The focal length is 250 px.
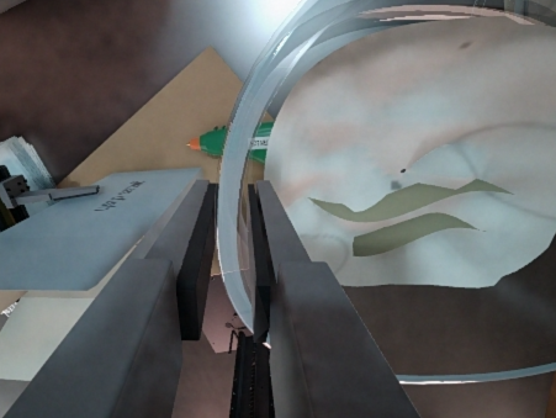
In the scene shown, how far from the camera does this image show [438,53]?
93mm

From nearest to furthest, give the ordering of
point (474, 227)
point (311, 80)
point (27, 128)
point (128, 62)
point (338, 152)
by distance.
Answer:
point (311, 80), point (338, 152), point (474, 227), point (128, 62), point (27, 128)

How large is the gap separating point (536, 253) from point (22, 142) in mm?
533

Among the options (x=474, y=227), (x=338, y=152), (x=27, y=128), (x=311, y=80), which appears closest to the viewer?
(x=311, y=80)

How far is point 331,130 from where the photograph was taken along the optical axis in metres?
0.10

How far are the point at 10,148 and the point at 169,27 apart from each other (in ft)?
0.96

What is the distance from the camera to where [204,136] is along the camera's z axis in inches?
11.68

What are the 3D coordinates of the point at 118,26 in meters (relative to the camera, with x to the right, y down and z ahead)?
(-0.197, -0.224, 0.262)

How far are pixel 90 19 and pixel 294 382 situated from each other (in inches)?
16.18

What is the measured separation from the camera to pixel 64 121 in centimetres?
30.0

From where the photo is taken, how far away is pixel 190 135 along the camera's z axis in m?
0.32

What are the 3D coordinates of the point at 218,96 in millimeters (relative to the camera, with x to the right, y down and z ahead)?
(-81, -145, 304)

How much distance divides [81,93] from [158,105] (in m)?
0.11

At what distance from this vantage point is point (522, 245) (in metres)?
0.13

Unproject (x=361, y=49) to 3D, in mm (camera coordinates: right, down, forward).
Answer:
(25, -52, 86)

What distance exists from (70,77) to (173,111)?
14.5 cm

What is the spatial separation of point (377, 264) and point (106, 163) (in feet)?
1.23

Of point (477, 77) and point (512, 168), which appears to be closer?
point (477, 77)

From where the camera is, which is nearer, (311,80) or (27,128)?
(311,80)

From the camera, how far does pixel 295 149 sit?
95 mm

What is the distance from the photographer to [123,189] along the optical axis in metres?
0.27

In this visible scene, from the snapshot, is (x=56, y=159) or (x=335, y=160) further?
(x=56, y=159)

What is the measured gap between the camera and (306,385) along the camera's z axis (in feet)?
0.07
